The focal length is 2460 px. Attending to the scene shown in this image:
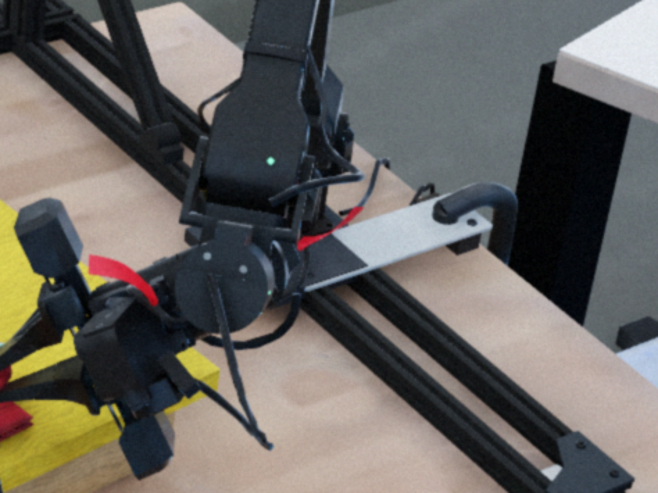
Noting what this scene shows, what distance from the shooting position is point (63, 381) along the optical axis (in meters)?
1.59

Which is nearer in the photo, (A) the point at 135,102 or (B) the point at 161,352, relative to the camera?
(B) the point at 161,352

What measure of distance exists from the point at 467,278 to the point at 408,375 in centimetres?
17.5

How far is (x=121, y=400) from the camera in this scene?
1.60 meters

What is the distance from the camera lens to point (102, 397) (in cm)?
153.8

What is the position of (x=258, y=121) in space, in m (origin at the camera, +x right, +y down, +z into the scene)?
(-0.045, -0.080, 1.579)

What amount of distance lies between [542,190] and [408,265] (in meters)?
0.48

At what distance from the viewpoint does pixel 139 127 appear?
2101mm

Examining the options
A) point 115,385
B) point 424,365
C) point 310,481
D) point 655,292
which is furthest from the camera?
point 655,292

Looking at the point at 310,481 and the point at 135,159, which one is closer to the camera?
the point at 310,481

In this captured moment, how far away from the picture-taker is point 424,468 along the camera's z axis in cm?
180.4

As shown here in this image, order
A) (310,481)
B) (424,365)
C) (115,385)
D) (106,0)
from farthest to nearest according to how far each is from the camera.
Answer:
1. (106,0)
2. (424,365)
3. (310,481)
4. (115,385)

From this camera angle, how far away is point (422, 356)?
6.290 feet

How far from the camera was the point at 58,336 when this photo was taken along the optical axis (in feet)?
5.16

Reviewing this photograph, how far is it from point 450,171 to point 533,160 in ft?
3.54

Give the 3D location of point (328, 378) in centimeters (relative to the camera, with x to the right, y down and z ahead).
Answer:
(-0.1, 10.1, 187.9)

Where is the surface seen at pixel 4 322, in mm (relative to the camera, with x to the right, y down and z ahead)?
(-230, 54, 1750)

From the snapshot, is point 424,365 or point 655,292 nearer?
point 424,365

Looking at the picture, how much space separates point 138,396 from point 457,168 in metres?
2.06

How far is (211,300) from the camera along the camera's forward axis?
4.915 ft

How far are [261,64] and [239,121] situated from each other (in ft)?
0.15

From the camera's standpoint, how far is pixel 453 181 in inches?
138.87

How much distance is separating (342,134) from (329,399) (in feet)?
0.69
